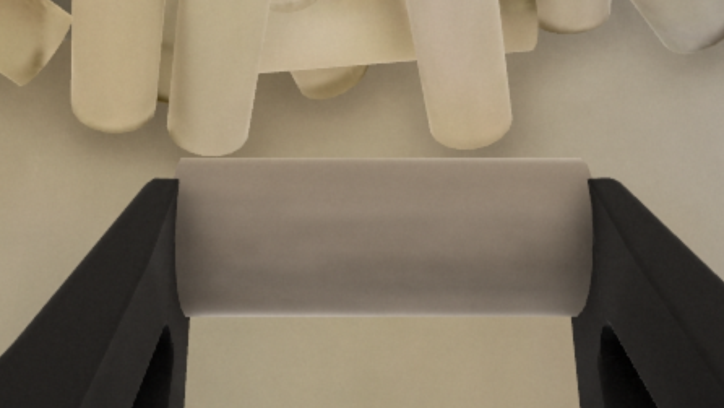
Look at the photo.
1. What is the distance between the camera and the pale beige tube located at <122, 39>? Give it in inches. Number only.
7.2
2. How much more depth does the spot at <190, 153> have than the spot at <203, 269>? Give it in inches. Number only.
4.4
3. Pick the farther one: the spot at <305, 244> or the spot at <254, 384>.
spot at <254, 384>
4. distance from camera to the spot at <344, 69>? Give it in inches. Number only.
8.5
